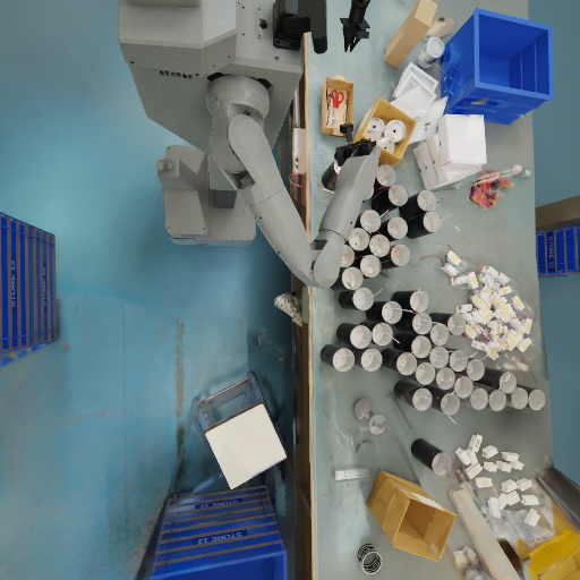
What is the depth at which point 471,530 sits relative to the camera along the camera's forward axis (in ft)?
5.17

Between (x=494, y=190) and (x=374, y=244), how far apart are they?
0.76 metres

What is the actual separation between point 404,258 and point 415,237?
0.17 meters

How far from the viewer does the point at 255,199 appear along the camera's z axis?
33.91 inches

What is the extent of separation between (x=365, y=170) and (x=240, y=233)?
105.9cm

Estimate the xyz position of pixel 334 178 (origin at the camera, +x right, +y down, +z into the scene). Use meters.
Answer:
(0.186, -0.464, 1.405)

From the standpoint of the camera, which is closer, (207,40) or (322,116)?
(207,40)

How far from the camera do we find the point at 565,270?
7.318 ft

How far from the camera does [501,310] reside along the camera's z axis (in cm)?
163.8

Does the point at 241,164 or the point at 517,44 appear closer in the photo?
the point at 241,164

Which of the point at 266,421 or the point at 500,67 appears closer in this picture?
the point at 266,421

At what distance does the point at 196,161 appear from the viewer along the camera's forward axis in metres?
1.77

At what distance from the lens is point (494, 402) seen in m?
1.56

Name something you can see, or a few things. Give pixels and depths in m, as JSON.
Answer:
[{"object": "blue crate", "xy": [499, 83], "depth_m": 1.747}, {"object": "small brown cardboard tray", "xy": [338, 84], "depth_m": 1.513}, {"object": "white cardboard box", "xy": [455, 134], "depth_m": 1.437}, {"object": "white topped stool", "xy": [239, 461], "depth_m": 1.611}, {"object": "large brown carton", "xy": [412, 506], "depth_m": 1.525}]

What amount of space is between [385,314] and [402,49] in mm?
1186

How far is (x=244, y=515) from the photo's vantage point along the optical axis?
192.0 cm

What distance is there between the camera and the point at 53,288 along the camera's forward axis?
1977 millimetres

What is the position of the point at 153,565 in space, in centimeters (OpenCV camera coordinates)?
(-63.2, 127.7, 156.4)
